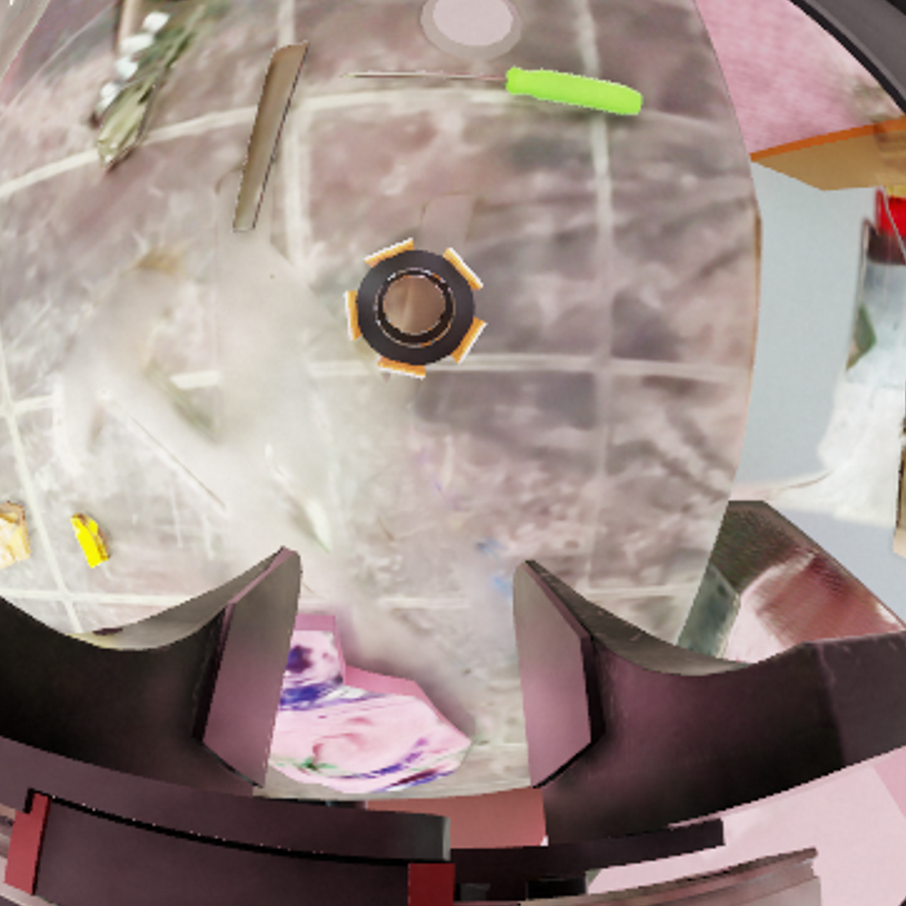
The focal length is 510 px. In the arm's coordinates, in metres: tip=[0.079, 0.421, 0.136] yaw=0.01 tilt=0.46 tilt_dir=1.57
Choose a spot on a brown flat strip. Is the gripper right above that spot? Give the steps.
Brown flat strip: at (274, 106)
Where the gripper would land: (408, 430)
Gap right in the image: about -0.072 m
Gap up in the image: about 0.168 m
Image right, in the arm's axes = (cos(yaw), sin(yaw)) = (cos(0.01), sin(0.01)) = (1.000, 0.010)
Image up, in the arm's axes = (-sin(yaw), cos(yaw)) = (-0.010, 1.000)
Move = gap right * image right + gap up * image up = -0.072 * (1.000, 0.010) + 0.168 * (-0.010, 1.000) = (-0.074, 0.167) m
New position = tip + move = (0.079, 0.421) + (-0.074, 0.167) = (0.005, 0.588) m
Distance to move = sqrt((-0.074)^2 + 0.167^2) = 0.183 m
Lined up (within 0.02 m)? 0.183 >= 0.02, so no
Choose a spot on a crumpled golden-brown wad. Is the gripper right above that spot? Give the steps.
Crumpled golden-brown wad: at (1, 529)
Where the gripper would land: (408, 430)
Gap right in the image: about -0.275 m
Gap up in the image: about -0.064 m
Image right, in the arm's axes = (cos(yaw), sin(yaw)) = (cos(0.01), sin(0.01)) = (1.000, 0.010)
Image up, in the arm's axes = (-sin(yaw), cos(yaw)) = (-0.010, 1.000)
Move = gap right * image right + gap up * image up = -0.275 * (1.000, 0.010) + (-0.064) * (-0.010, 1.000) = (-0.274, -0.067) m
New position = tip + move = (0.079, 0.421) + (-0.274, -0.067) = (-0.195, 0.354) m
Distance to move = sqrt((-0.274)^2 + (-0.067)^2) = 0.282 m
Lined up (within 0.02 m)? 0.282 >= 0.02, so no
